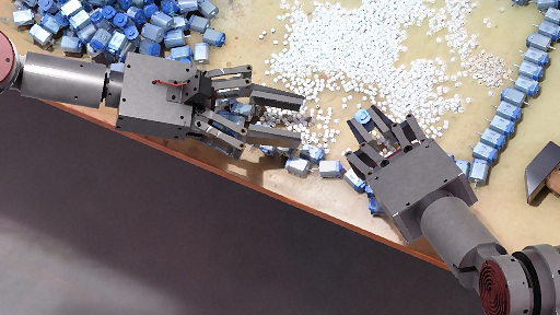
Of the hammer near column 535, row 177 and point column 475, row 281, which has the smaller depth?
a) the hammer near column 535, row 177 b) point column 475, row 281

b

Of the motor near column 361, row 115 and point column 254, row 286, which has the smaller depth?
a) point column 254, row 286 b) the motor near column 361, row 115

b

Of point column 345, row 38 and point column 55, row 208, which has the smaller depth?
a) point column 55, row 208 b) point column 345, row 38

b

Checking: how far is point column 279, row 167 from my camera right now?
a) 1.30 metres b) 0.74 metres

a

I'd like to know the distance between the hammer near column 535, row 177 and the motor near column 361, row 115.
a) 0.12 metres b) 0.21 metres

b

